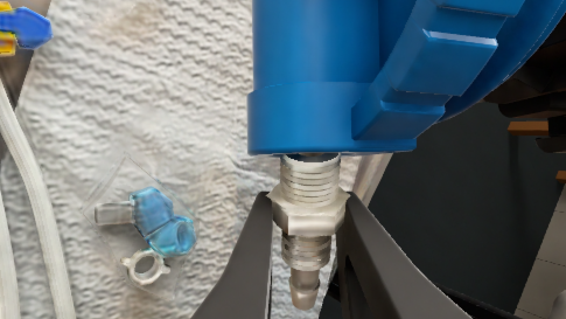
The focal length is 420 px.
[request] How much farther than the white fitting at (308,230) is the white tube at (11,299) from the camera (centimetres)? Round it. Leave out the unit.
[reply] 10
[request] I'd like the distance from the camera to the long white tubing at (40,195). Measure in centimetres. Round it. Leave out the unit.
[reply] 20
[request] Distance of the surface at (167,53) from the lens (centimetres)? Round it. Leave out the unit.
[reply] 23
